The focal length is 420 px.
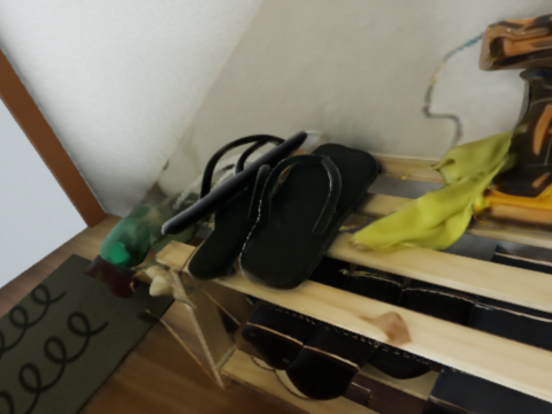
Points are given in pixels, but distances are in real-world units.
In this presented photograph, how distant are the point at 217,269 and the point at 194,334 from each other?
426 mm

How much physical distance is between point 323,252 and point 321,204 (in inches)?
3.06

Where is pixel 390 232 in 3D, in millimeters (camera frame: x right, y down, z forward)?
(134, 30, 486)

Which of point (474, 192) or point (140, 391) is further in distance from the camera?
point (140, 391)

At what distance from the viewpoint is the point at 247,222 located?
0.57m

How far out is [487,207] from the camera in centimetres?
44.2

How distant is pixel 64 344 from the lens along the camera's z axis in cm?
96.3

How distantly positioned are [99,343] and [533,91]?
0.92m

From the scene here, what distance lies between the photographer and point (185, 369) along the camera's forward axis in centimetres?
81.7

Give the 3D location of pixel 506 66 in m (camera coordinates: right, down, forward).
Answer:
(0.230, -0.140, 0.407)

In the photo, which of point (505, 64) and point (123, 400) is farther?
point (123, 400)

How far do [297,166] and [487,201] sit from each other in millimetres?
282

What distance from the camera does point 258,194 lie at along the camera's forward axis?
573 mm

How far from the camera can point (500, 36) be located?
1.335 feet

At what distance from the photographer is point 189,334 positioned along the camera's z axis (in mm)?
889

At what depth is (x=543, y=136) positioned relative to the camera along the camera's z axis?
41.6cm

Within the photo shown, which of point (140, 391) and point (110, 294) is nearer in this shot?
point (140, 391)
